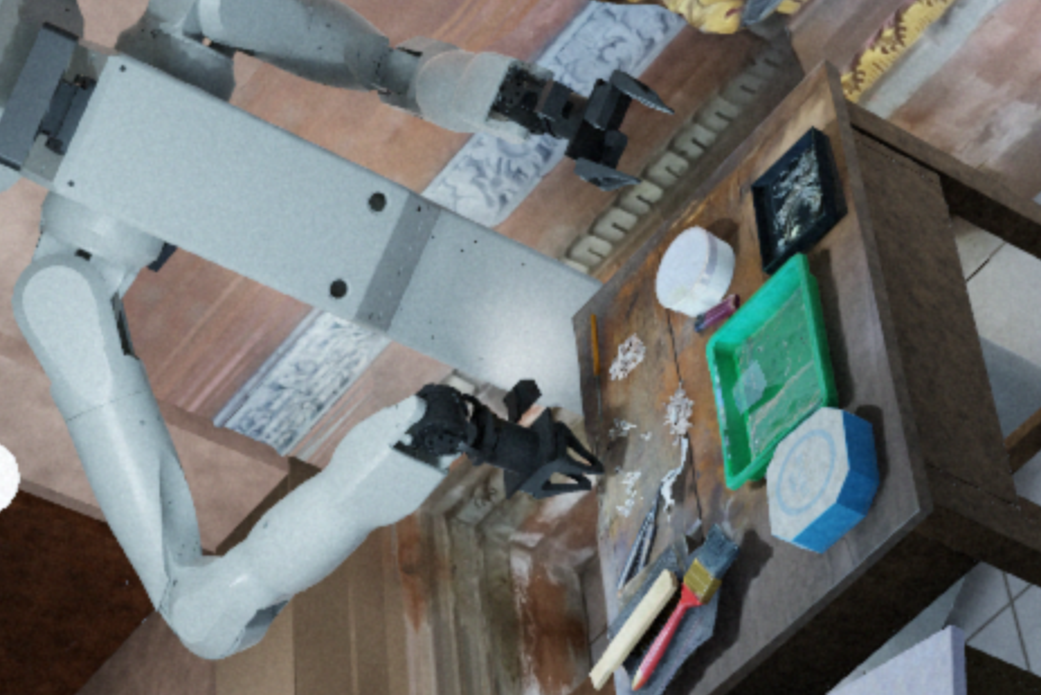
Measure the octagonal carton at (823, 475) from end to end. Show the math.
True size ~ 15.3 cm
Opposite edges: (794, 544), (850, 413)
Size in pixels = sqrt((850 - 794)**2 + (544 - 413)**2) = 142 px
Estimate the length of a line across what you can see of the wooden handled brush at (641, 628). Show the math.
True size ~ 16.3 cm
Opposite edges: (597, 690), (677, 578)
Size in pixels = sqrt((677 - 597)**2 + (690 - 578)**2) = 138 px
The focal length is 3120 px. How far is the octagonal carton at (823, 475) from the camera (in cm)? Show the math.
Distance = focal length * true size / size in pixels = 3120 * 15.3 / 142 = 336.2 cm
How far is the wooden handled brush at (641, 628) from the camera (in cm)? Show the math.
Distance = focal length * true size / size in pixels = 3120 * 16.3 / 138 = 368.5 cm
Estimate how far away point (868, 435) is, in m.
3.376
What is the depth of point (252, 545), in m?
3.769
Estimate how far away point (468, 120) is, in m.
3.915
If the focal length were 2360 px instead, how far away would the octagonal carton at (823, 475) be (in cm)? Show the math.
Distance = focal length * true size / size in pixels = 2360 * 15.3 / 142 = 254.3 cm
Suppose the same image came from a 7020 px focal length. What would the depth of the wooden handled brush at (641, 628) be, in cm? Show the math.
Distance = focal length * true size / size in pixels = 7020 * 16.3 / 138 = 829.2 cm
